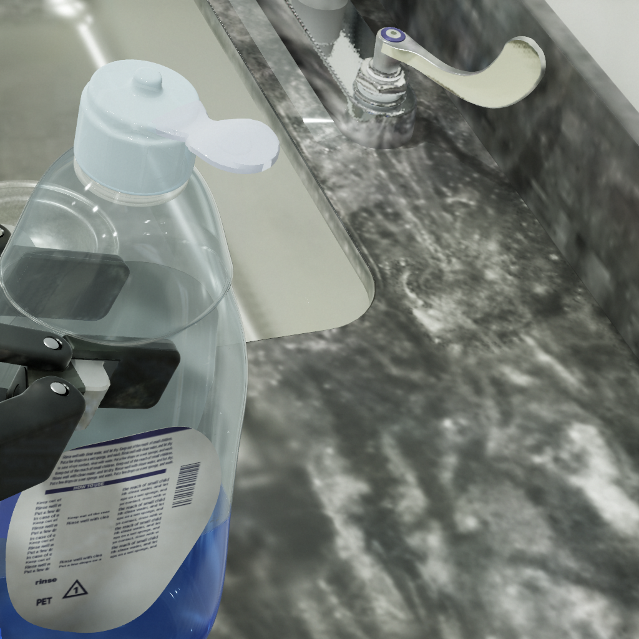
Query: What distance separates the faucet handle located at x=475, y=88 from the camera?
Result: ~96.3 cm
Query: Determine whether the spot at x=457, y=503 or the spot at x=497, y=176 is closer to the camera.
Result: the spot at x=457, y=503
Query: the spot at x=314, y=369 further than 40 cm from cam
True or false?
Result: true
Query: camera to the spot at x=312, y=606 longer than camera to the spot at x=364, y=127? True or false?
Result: false
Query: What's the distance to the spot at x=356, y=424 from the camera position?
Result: ~84.3 cm
